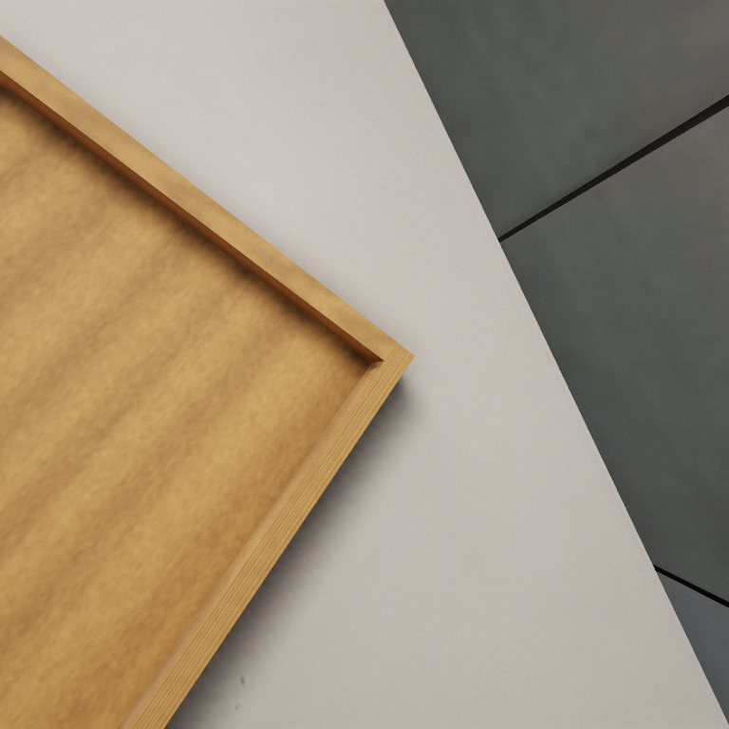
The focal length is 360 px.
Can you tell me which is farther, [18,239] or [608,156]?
[608,156]

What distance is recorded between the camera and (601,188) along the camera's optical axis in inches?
9.25

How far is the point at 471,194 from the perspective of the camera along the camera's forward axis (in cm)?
16.2

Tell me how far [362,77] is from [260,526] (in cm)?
18.3

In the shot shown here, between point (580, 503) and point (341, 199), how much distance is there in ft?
0.57

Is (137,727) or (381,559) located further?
(381,559)

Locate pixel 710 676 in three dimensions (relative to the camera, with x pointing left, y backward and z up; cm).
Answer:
(-37.5, -38.7, -33.8)

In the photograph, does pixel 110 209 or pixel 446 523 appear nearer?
pixel 110 209

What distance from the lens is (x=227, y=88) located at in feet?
0.45

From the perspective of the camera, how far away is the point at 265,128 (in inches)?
5.54

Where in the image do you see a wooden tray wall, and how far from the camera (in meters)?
[181,678], 0.104 meters

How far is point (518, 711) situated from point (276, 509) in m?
0.15

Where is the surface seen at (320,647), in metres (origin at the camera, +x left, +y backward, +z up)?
(0.017, -0.137, -0.109)

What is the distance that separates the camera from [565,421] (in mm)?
168

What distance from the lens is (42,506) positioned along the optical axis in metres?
0.11

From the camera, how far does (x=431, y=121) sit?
0.16m

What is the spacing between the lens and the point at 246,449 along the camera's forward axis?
0.415ft

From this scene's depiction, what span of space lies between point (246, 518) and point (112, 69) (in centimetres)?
16.8
